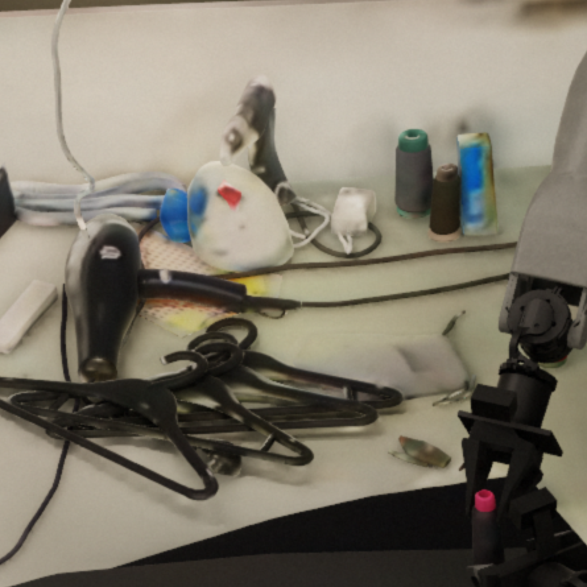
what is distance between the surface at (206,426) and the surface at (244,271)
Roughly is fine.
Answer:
1 foot
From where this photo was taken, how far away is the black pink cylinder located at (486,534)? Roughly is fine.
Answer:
11 feet
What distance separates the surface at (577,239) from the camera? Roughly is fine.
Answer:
11 feet
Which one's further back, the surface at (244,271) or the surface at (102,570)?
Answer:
the surface at (244,271)
